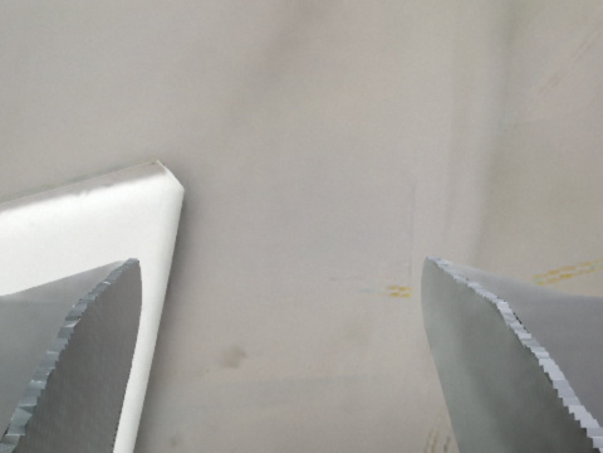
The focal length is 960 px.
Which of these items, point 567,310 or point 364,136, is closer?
point 567,310

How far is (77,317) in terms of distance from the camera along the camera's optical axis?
2.93 inches

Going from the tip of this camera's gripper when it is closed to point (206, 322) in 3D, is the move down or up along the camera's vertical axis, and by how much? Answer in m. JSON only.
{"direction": "down", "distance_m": 0.022}

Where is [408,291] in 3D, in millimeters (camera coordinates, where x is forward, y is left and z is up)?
(264, -29, -18)

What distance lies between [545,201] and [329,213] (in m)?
0.062

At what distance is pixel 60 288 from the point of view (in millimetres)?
87

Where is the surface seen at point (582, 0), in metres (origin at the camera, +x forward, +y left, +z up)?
(0.278, -0.080, 0.064)

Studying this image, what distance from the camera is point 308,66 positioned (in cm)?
30.8

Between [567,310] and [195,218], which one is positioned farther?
[195,218]

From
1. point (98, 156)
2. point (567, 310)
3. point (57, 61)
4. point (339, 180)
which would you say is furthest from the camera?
point (57, 61)

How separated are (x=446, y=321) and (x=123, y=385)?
3.4cm

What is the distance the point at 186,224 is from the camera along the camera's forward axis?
0.993 feet

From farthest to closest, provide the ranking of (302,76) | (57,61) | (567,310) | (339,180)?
(57,61) > (302,76) > (339,180) > (567,310)

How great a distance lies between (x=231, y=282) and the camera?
28.8 centimetres

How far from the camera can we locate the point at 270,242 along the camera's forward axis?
28.8cm

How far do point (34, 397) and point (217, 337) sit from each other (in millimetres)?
223

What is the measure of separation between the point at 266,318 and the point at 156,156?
0.246ft

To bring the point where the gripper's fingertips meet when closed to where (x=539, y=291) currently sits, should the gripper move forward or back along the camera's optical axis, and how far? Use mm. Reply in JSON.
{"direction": "back", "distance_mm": 28}

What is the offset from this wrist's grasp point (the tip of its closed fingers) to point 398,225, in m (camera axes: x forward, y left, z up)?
(0.158, -0.030, 0.007)

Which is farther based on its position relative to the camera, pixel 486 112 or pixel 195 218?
pixel 195 218

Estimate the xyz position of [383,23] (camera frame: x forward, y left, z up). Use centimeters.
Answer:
(30.3, -2.6, 6.4)

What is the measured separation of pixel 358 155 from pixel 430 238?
0.036 m

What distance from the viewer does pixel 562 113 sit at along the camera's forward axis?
0.875ft

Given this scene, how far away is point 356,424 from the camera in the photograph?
0.837 ft

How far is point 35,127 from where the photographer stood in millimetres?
347

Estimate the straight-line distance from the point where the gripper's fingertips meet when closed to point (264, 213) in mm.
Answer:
179

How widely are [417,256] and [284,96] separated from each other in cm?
7.4
